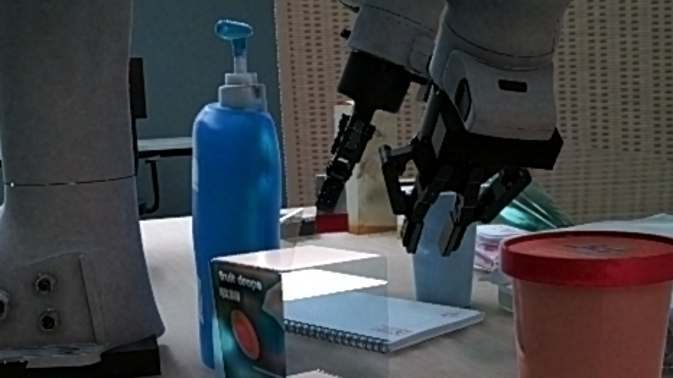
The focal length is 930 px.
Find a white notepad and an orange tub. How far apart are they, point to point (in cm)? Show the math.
White notepad: at (436, 322), depth ≈ 85.1 cm
Orange tub: at (585, 370), depth ≈ 58.1 cm
Offset in the image plane ≈ 4.8 cm
Depth offset = 85.1 − 58.1 = 27.0 cm
Total distance = √(offset in the image plane² + depth offset²) = √(4.8² + 27.0²) = 27.4 cm
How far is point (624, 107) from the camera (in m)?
1.990
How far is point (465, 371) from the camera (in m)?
0.734
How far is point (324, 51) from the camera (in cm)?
209.3
